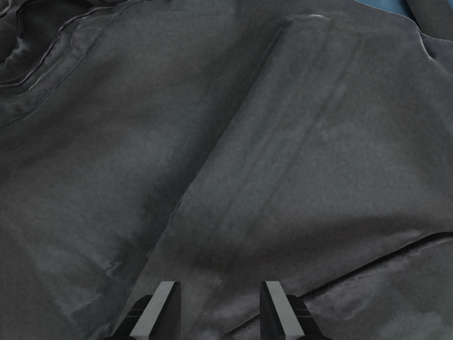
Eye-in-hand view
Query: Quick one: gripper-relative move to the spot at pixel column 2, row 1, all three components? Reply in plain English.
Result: Looks like 0.119 m to the left, 0.142 m up and 0.055 m forward.
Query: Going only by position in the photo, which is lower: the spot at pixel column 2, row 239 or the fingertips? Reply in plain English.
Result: In the photo, the fingertips appear lower than the spot at pixel column 2, row 239.
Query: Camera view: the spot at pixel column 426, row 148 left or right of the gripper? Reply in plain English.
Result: For the spot at pixel column 426, row 148, it's right.
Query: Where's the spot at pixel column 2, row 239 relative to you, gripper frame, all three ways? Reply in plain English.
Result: It needs 0.112 m to the left, 0.016 m up and 0.043 m forward.
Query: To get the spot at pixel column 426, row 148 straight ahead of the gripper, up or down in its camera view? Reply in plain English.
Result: Head up to aim at the spot at pixel column 426, row 148.
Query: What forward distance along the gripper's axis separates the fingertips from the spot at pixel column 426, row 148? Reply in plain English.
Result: 0.043 m forward.
